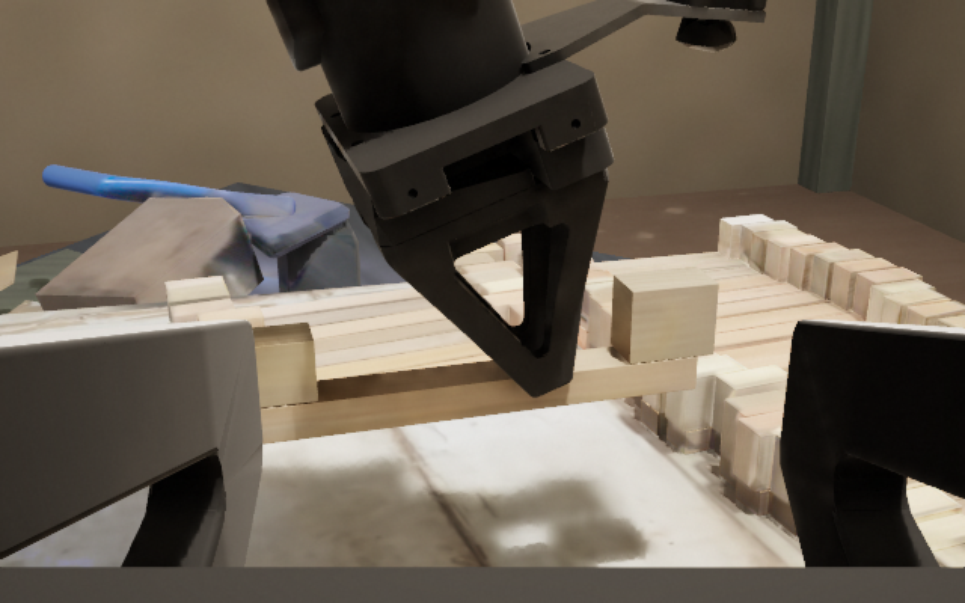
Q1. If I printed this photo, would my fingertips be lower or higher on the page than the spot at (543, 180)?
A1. lower

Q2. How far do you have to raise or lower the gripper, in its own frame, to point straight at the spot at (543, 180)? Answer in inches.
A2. down 1.5 inches

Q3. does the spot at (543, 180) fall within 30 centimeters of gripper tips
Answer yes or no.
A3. yes

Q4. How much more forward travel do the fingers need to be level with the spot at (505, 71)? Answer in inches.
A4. 8.2 inches

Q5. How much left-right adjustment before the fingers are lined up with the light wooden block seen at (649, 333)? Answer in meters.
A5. right 0.050 meters

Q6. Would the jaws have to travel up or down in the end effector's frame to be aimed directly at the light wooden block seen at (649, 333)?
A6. down

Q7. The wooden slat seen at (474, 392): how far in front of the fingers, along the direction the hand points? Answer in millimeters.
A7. 221 millimeters

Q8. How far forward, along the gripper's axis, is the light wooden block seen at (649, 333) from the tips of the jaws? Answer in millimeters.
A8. 236 millimeters

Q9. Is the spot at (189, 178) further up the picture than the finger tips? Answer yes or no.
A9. yes

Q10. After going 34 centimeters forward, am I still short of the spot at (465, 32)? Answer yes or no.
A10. no

